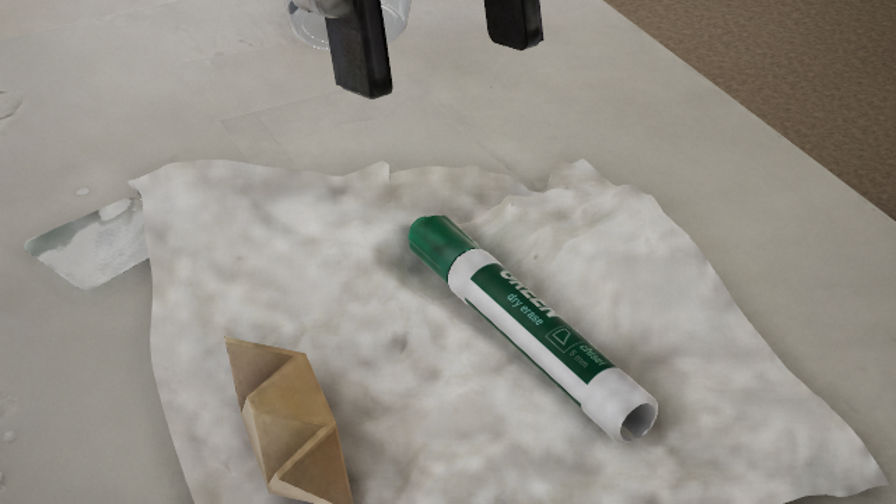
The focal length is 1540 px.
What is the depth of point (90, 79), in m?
0.650
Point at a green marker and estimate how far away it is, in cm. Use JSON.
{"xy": [508, 311], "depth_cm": 50.1}
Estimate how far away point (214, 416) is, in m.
0.478
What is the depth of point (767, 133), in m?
0.624
